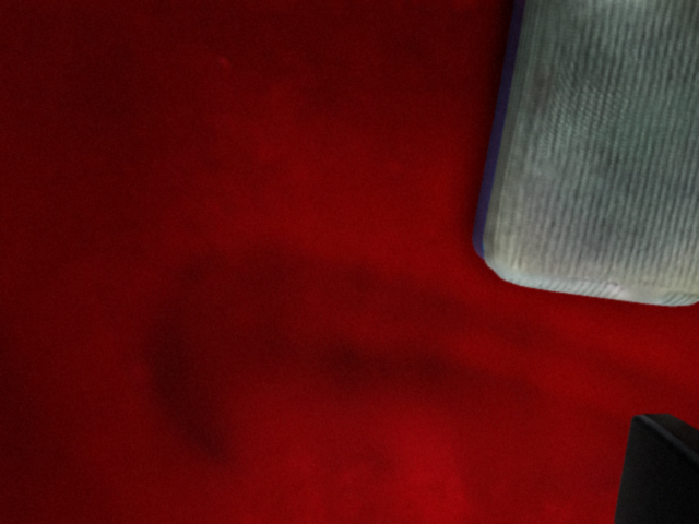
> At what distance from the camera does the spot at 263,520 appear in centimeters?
21.0 centimetres
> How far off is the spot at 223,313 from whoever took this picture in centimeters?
20.0 centimetres
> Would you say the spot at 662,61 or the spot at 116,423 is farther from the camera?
the spot at 116,423
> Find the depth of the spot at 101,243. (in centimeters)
19.6 centimetres
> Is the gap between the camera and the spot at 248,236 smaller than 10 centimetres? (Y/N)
N
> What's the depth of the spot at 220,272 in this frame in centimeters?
19.9 centimetres
